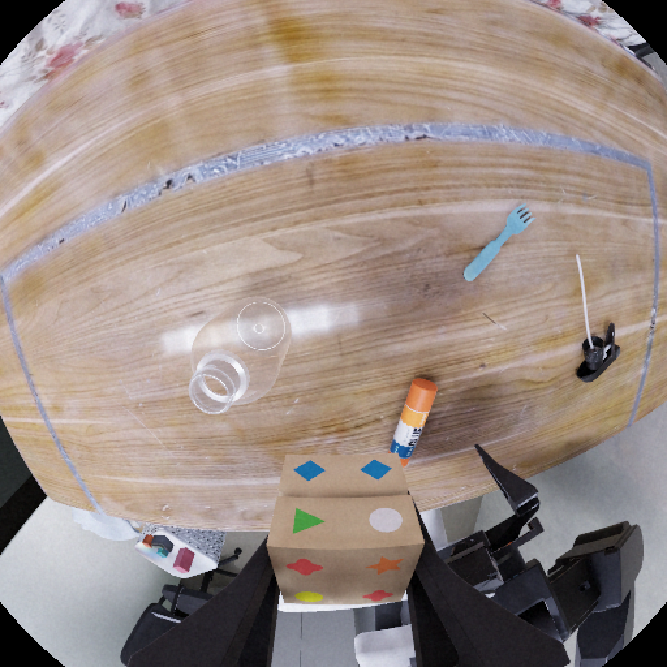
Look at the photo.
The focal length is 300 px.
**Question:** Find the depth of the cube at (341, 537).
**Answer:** 2.9 in

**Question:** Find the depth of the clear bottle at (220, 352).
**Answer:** 6.4 in

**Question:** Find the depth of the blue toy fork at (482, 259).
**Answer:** 10.2 in

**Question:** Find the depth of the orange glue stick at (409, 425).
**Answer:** 11.1 in

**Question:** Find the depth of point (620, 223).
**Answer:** 9.7 in

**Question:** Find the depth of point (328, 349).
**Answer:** 11.2 in

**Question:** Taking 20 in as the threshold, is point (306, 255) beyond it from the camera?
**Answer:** No

